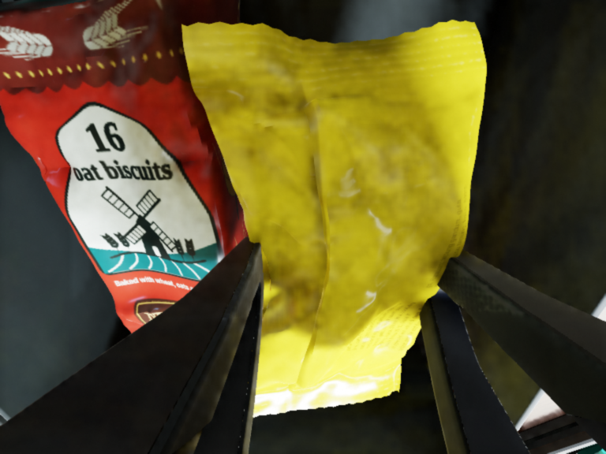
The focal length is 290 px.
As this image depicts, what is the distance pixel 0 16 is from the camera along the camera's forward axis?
0.068 m

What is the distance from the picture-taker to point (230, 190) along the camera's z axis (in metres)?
0.090

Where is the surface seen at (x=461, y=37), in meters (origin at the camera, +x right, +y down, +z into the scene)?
(0.035, -0.042, 0.063)

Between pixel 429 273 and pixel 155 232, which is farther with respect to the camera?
pixel 155 232

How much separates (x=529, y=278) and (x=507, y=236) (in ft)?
0.050

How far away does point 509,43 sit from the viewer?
93mm

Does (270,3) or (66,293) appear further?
(66,293)

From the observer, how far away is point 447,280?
68 millimetres

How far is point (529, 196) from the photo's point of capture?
3.29 inches

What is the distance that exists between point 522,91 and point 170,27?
0.098 m

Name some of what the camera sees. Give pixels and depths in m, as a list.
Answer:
- yellow snack wrapper [383,189]: 0.055 m

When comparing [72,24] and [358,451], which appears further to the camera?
[358,451]

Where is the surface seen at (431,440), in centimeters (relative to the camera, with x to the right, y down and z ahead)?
(5.9, 9.8, 13.2)

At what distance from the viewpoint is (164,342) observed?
38 mm

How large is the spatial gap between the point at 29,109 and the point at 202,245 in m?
0.058

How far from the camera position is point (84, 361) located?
0.459 ft

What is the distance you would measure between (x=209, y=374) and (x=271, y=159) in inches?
1.42

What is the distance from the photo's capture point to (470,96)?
64 millimetres
